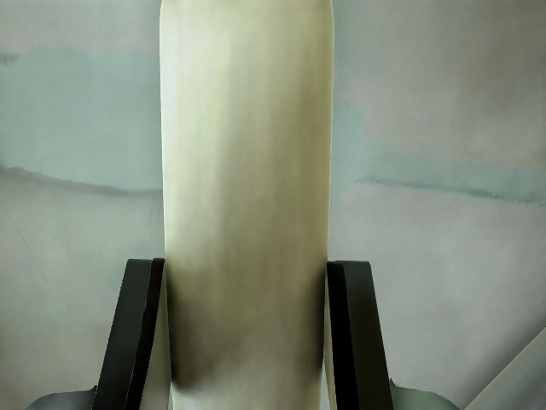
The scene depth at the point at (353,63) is 15 centimeters.
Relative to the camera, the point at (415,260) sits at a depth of 17 centimeters.
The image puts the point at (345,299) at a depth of 11 centimeters.
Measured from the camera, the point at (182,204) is 11 centimeters away.
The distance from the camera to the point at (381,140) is 16 centimeters.
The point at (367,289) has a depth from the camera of 11 centimeters.
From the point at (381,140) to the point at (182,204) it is 7 centimeters.
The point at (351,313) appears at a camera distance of 11 centimeters.
